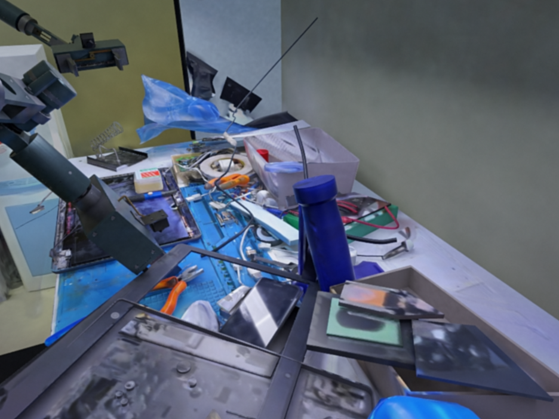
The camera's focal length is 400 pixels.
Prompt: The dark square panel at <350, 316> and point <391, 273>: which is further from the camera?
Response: point <391, 273>

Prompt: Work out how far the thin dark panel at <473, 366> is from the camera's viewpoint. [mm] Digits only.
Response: 353

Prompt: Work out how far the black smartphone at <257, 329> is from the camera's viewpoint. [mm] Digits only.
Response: 476

